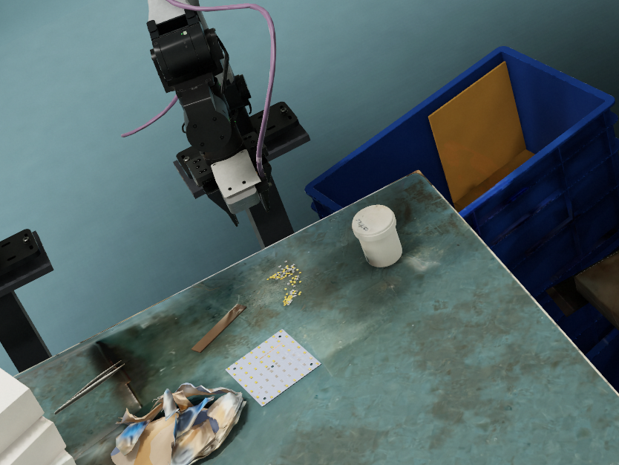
Need the farther of the white led circuit board at 254,364 and the blue crate at 559,215 from the camera.
A) the white led circuit board
B) the blue crate
Answer:
B)
Need the farther of the point at 372,233 and the point at 615,275 from the camera.
A) the point at 372,233
B) the point at 615,275
Answer:
B)
Can you tell how far the point at 333,169 is from the camera?
A) 2.56 meters
B) 1.40 meters
Answer:
A)
how far apart the blue crate at 559,215 and the white led circuit board at 254,364
A) 0.40 meters
B) 0.79 meters
Answer:
B)
